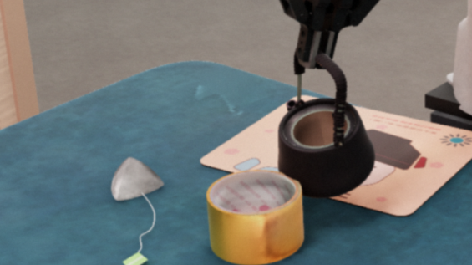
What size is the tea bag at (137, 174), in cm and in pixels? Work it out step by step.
Physical size ≈ 4.7 cm
Endpoints: (111, 186), (152, 169)
Apparent size = √((152 − 111)² + (186 − 169)²) = 44 px
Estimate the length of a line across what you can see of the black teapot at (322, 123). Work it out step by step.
Physical size ≈ 8.1 cm
Endpoints: (279, 122), (363, 124)
Apparent size = √((363 − 279)² + (124 − 122)²) = 84 px
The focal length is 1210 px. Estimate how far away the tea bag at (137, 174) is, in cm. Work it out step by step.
Distance from the camera = focal length × physical size / apparent size = 1210 × 4.7 / 44 = 129.2 cm
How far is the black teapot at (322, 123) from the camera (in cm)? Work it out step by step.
Distance from the camera = focal length × physical size / apparent size = 1210 × 8.1 / 84 = 116.7 cm
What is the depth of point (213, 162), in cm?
130.9
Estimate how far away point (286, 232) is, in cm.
112.0
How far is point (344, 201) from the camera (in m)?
1.226
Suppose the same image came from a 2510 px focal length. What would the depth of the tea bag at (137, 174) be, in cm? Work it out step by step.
Distance from the camera = focal length × physical size / apparent size = 2510 × 4.7 / 44 = 268.1 cm
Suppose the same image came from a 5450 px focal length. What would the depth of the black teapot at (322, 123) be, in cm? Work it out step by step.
Distance from the camera = focal length × physical size / apparent size = 5450 × 8.1 / 84 = 525.5 cm
